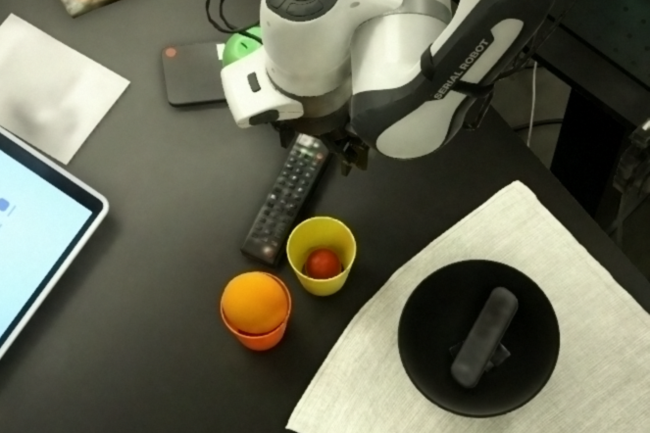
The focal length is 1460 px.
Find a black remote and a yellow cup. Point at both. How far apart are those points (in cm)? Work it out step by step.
Black remote: pixel (291, 184), depth ≈ 172.7 cm
Yellow cup: pixel (344, 248), depth ≈ 167.2 cm
Offset across the image ≈ 9.5 cm
Depth offset = 172.7 − 167.2 = 5.5 cm
Straight-line distance = √(offset across the image² + depth offset²) = √(9.5² + 5.5²) = 11.0 cm
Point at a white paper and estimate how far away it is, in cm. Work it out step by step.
Pixel: (62, 109)
Edge pixels: (10, 131), (63, 44)
Apparent size = √((63 − 10)² + (131 − 44)²) = 102 px
True size ≈ 13.4 cm
Distance = focal length × true size ÷ apparent size = 1460 × 13.4 ÷ 102 = 191.8 cm
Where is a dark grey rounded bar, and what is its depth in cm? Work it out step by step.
Pixel: (462, 366)
Edge pixels: (459, 383), (509, 291)
Apparent size = √((509 − 459)² + (383 − 291)²) = 105 px
True size ≈ 11.6 cm
Distance = focal length × true size ÷ apparent size = 1460 × 11.6 ÷ 105 = 161.3 cm
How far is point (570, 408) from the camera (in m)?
1.61
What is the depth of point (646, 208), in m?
2.49
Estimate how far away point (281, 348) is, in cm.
167.1
